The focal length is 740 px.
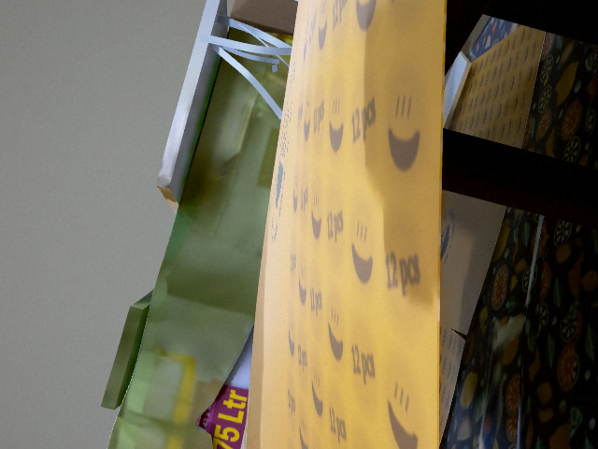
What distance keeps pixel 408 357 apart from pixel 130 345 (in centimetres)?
115.8

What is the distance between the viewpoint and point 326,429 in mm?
232

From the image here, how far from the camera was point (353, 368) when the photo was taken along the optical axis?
19.1 centimetres

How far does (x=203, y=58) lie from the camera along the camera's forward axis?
1.261 meters

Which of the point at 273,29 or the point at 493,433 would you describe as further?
the point at 273,29

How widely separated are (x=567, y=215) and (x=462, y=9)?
0.253 meters

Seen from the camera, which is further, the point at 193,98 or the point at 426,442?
the point at 193,98

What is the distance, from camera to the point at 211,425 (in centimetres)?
125.7

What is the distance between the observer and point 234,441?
1256 millimetres

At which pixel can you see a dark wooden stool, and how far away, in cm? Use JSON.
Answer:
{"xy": [528, 177], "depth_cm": 53.8}

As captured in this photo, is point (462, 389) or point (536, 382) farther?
point (462, 389)

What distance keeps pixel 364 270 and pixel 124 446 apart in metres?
1.129

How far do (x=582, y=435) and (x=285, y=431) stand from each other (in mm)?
297

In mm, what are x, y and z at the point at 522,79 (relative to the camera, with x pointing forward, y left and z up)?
(869, -262, 169)

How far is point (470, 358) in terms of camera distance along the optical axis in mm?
816

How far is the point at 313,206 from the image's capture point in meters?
0.240

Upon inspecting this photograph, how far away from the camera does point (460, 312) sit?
89.3 centimetres

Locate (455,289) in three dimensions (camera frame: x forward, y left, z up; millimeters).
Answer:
(944, -199, -83)
